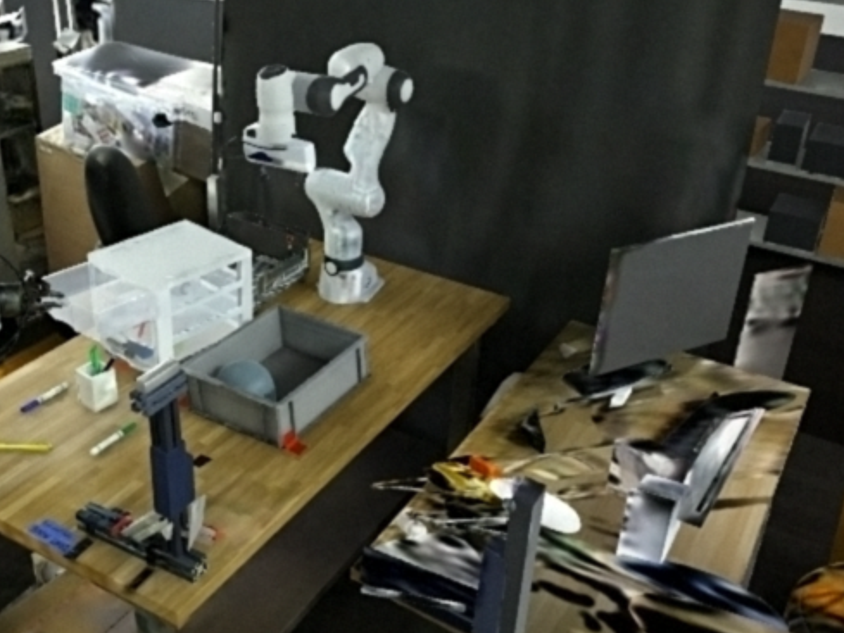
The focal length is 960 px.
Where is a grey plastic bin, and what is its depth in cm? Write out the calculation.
Position in the image: (297, 344)
Edges: (210, 420), (352, 329)
Apparent size = √((352 - 210)² + (420 - 329)²) = 169 px
Real size ≈ 43.3 cm
Distance = focal length · real size / apparent size = 960 · 43.3 / 169 = 246.0 cm
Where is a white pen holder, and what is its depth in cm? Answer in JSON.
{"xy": [94, 383], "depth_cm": 229.8}
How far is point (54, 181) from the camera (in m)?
3.957
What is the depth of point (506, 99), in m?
2.769
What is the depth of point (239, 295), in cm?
251.4
